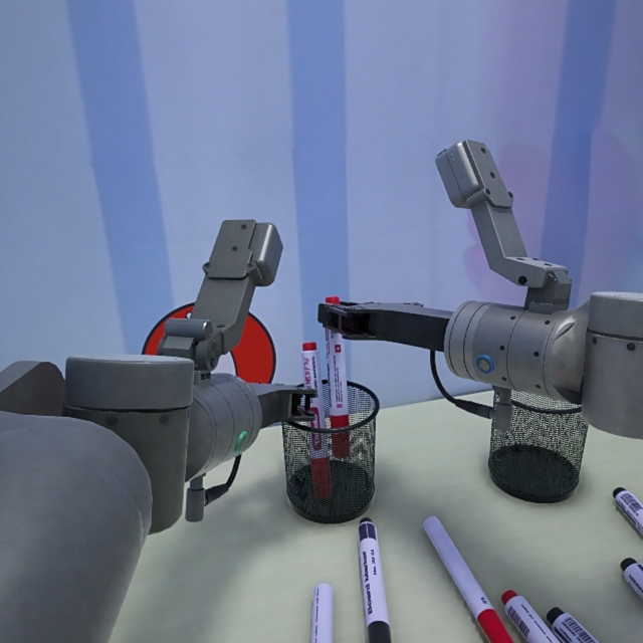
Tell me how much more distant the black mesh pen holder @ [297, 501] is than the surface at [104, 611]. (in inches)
Relative to the surface at [104, 611], the black mesh pen holder @ [297, 501] is further back by 14.2 in.
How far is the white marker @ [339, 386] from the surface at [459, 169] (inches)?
Measured point to point, the white marker @ [339, 386] and the surface at [459, 169] are 8.5 in apart.
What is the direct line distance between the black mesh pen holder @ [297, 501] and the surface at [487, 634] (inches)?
The real-world distance between the black mesh pen holder @ [297, 501] and the surface at [487, 634] is approximately 7.5 in.
